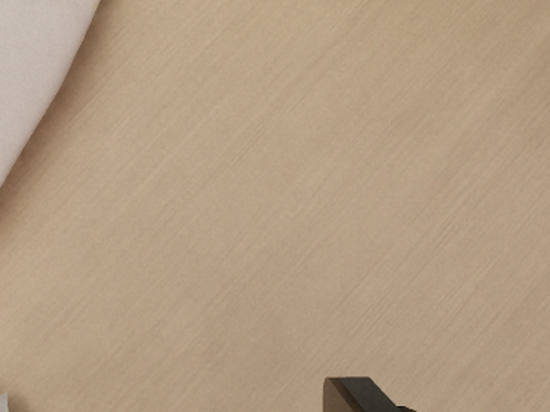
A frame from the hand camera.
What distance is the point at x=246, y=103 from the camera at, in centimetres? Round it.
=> 38 centimetres.
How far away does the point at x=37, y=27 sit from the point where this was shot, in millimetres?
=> 319 millimetres.
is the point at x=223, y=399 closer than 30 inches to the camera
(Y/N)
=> Y.
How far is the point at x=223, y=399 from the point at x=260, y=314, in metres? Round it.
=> 0.04 metres.
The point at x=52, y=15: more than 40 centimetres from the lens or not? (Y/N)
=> N.
